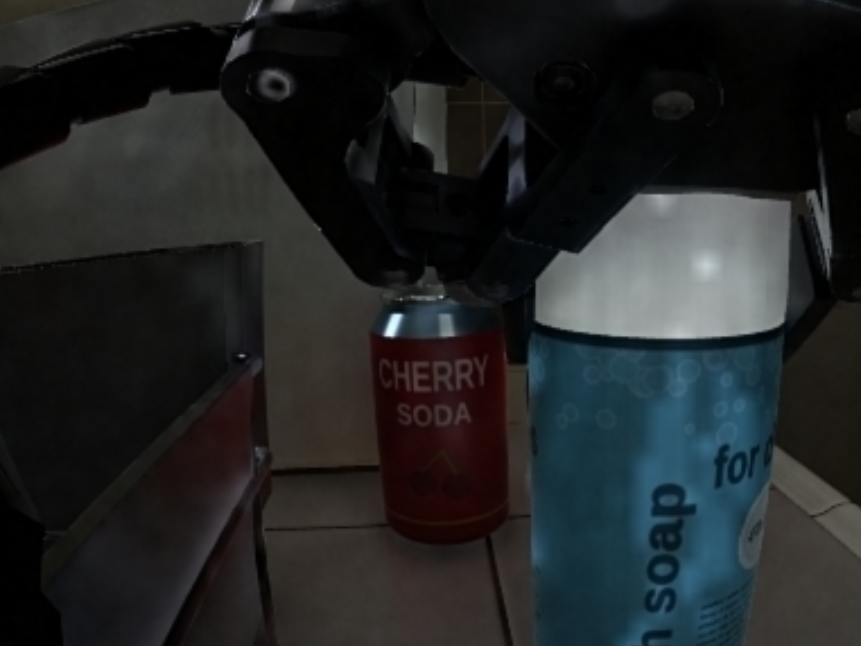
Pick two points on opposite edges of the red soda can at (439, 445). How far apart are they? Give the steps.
Real size ~ 13.1 cm
Edges: (435, 285), (443, 544)
Size in the image = sqrt((443 - 435)**2 + (544 - 285)**2) = 259 px
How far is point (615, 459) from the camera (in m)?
0.130
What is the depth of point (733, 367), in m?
0.124
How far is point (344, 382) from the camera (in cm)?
36.6
